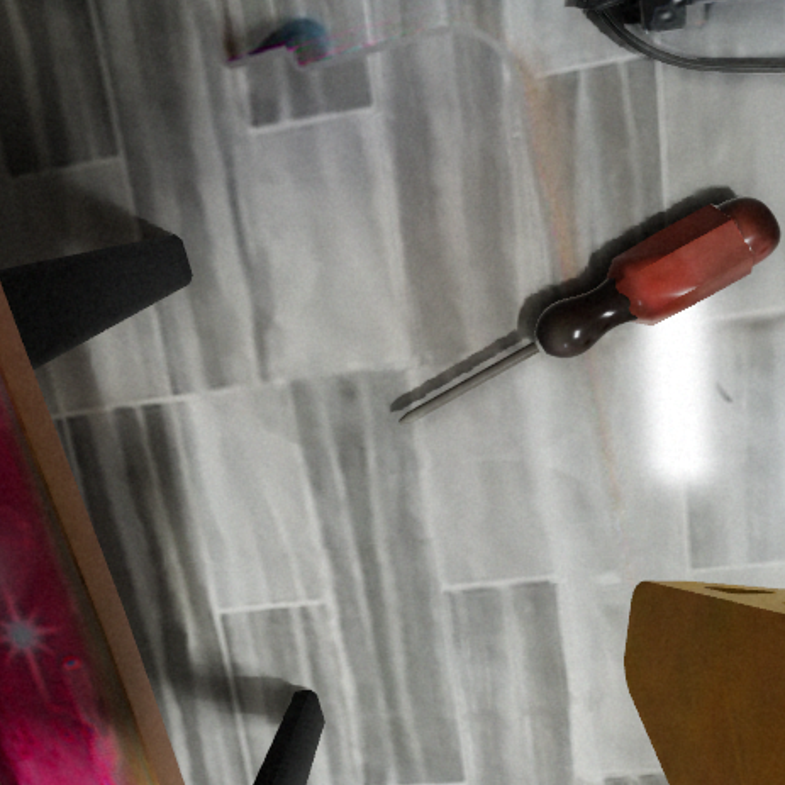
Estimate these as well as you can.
### How much is the width of the reddish-brown handled screwdriver at (x=673, y=273)?
0.039m

### Guess how far the reddish-brown handled screwdriver at (x=673, y=273) is from the lens.
0.390m

